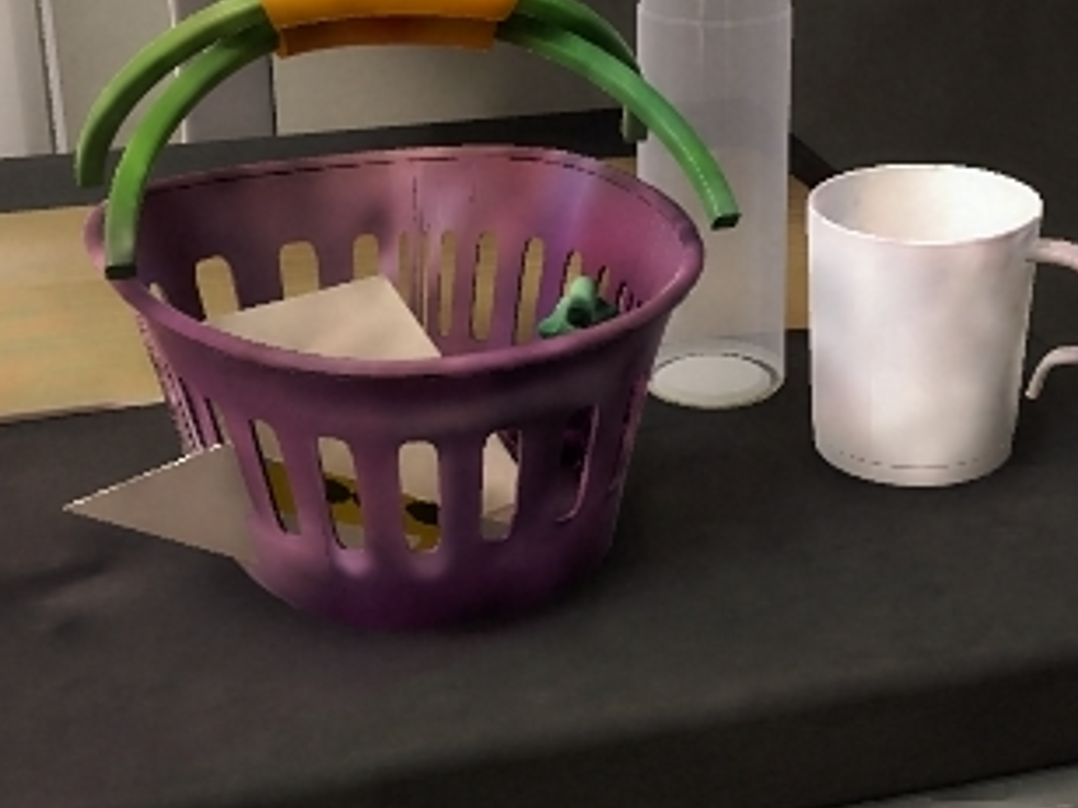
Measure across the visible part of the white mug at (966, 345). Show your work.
Actual size ≈ 10.2 cm
Edge pixels: (966, 168), (966, 478)
Size in the image = 478 - 168 = 310 px
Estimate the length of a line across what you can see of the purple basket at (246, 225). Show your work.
Actual size ≈ 16.6 cm
Edge pixels: (168, 401), (699, 136)
Size in the image = √((699 - 168)² + (401 - 136)²) = 593 px
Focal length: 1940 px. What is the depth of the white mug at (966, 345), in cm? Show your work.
Distance from the camera = focal length × actual size / size in the image = 1940 × 10.2 / 310 = 63.8 cm
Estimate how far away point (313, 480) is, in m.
0.500
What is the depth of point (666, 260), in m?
0.565
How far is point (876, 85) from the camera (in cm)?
166.3
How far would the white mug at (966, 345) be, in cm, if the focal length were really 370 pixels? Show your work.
Distance from the camera = focal length × actual size / size in the image = 370 × 10.2 / 310 = 12.2 cm
